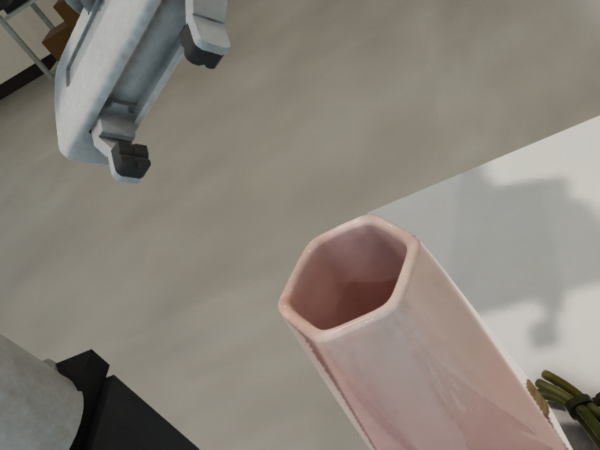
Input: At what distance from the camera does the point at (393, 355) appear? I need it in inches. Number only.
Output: 10.5
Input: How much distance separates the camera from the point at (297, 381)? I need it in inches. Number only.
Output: 64.3
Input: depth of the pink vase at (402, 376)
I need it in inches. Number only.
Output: 10.8
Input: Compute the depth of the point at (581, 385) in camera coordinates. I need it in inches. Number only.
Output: 16.4
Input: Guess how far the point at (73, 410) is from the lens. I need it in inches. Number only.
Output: 23.4
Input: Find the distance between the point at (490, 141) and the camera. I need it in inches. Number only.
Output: 74.6
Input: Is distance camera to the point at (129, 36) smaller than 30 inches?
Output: Yes.
